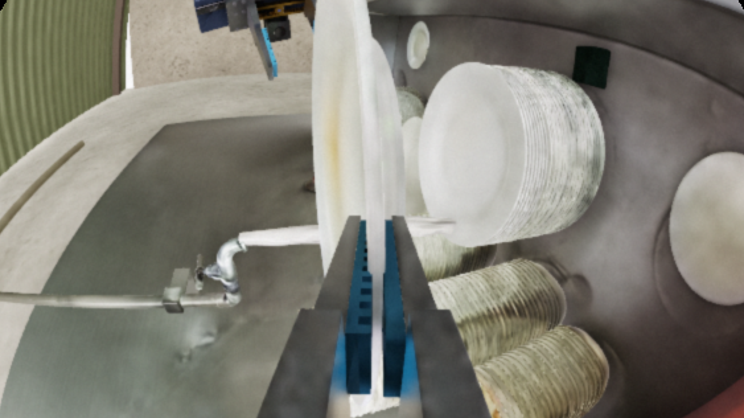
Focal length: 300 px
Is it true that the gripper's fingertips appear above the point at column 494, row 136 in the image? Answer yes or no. No.
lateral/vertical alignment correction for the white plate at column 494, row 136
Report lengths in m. Right: 0.145 meters, up: 0.013 meters.
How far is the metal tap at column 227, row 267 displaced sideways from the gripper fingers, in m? Left: 0.191 meters.
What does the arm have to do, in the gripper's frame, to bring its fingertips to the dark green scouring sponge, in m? Right: 0.277 meters, up: 0.118 meters, forward: 0.261 meters.
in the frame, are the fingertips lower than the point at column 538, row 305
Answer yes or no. No.
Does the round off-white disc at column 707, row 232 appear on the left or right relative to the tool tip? Right.
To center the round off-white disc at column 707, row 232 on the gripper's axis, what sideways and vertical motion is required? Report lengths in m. Right: 0.335 meters, down: 0.028 meters.
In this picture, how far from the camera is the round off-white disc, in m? 0.158 meters.
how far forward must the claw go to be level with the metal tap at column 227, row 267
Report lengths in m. 0.219 meters.
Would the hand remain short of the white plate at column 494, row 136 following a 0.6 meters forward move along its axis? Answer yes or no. No.
